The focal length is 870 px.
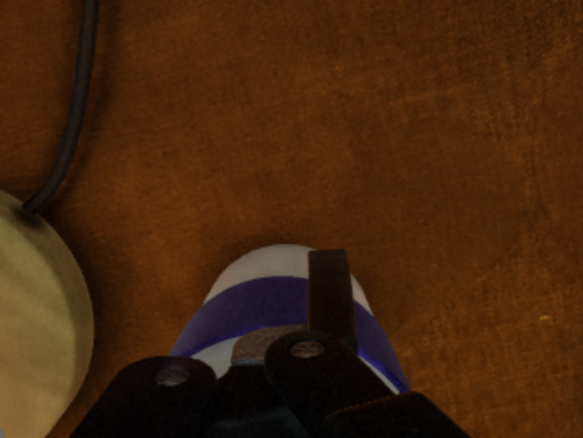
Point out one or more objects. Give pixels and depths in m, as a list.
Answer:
- black cable (89, 27): 0.312 m

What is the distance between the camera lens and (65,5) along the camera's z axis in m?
0.330

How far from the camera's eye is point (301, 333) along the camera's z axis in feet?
0.404

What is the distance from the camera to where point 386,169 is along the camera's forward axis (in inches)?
13.38

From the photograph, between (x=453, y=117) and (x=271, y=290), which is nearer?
(x=271, y=290)

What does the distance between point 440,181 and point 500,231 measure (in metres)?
0.031

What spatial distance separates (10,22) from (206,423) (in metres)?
0.258

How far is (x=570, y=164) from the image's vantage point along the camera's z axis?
33.6 centimetres

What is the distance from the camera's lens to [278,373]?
114mm

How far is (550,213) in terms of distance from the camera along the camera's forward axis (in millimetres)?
340

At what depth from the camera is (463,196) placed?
341mm

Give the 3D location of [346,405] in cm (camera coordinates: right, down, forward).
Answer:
(0.7, 2.3, 10.5)

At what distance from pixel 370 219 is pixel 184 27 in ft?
0.336

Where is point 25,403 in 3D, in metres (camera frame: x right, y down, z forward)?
(-0.103, 0.072, 0.333)

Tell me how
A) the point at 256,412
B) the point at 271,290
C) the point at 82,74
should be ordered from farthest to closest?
the point at 82,74 → the point at 271,290 → the point at 256,412

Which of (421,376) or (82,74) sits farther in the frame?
(421,376)

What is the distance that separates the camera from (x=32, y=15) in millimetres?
332

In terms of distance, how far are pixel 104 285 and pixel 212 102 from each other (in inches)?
3.39
